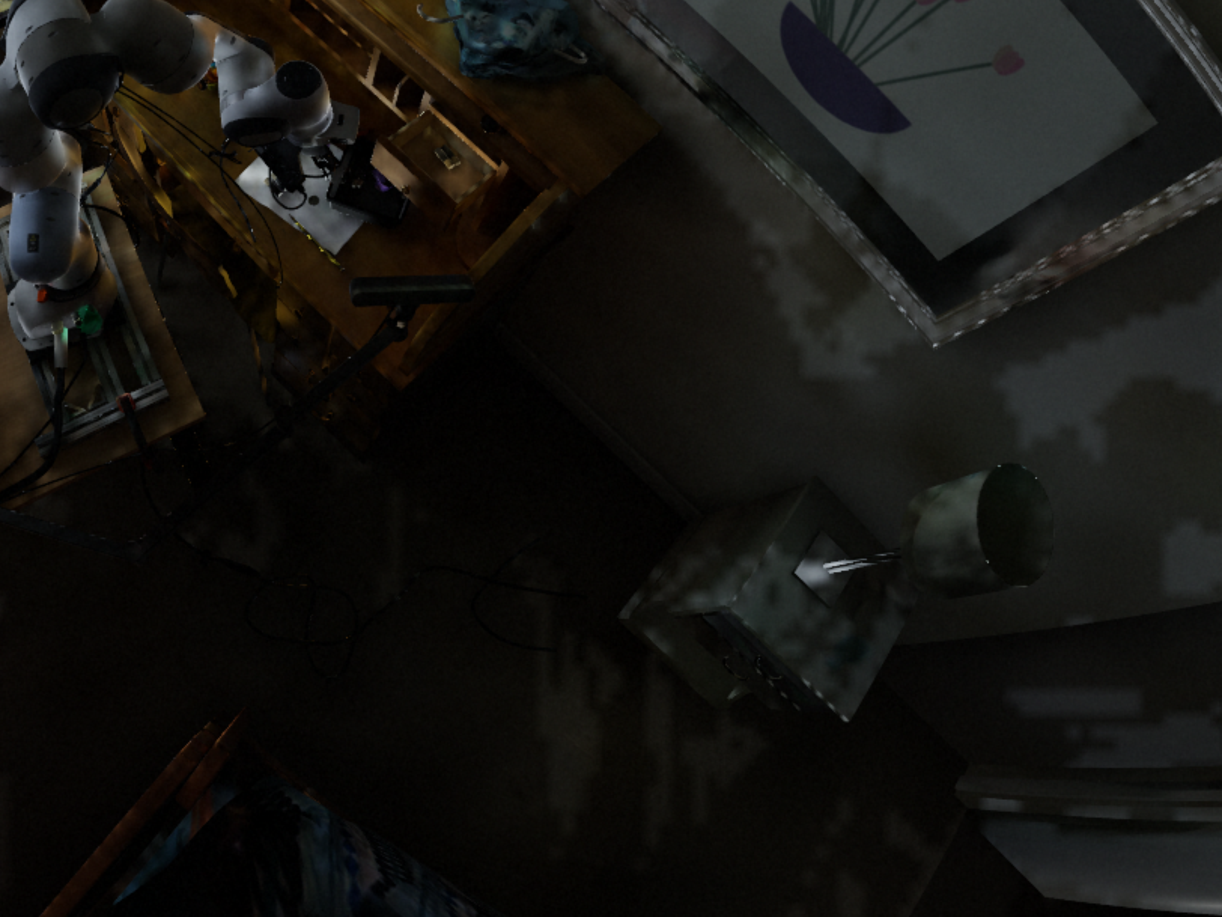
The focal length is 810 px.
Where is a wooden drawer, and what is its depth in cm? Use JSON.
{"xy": [407, 149], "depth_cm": 153.7}
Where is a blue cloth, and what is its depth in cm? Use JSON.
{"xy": [491, 23], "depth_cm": 127.2}
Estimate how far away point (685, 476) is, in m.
2.39
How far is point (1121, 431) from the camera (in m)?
1.25
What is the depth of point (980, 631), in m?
1.95
